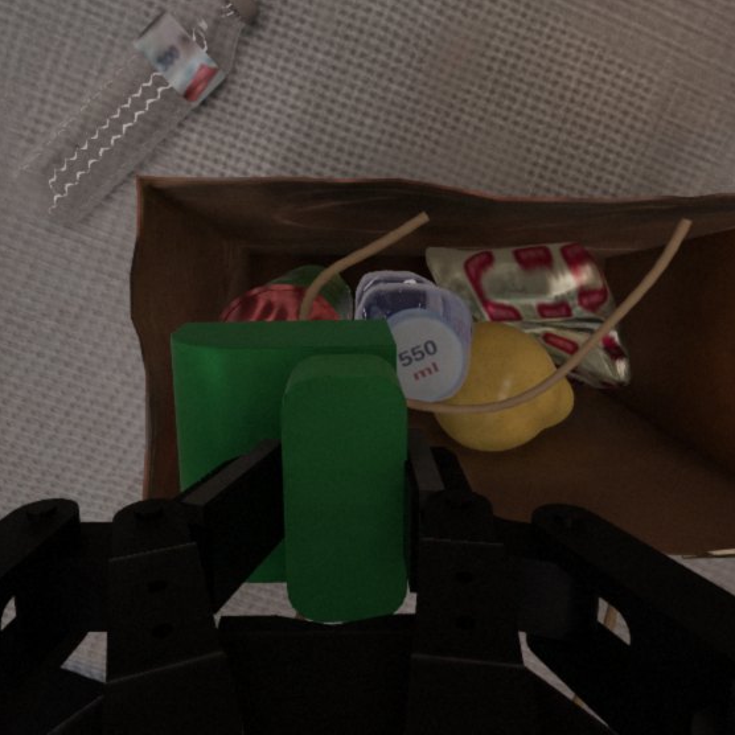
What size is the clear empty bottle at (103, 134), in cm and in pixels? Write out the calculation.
True span: about 19.1 cm
Opposite edges: (34, 204), (232, 6)
Span in pixels = sqrt((232 - 34)^2 + (204 - 6)^2) = 280 px
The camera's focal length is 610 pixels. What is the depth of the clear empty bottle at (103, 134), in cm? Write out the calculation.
Depth = focal length * true span / span in pixels = 610 * 19.1 / 280 = 41.6 cm
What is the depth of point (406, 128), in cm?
46.3
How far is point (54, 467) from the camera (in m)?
0.496
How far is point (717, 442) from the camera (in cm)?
32.1
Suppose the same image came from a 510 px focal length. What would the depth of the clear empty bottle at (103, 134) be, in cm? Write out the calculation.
Depth = focal length * true span / span in pixels = 510 * 19.1 / 280 = 34.8 cm
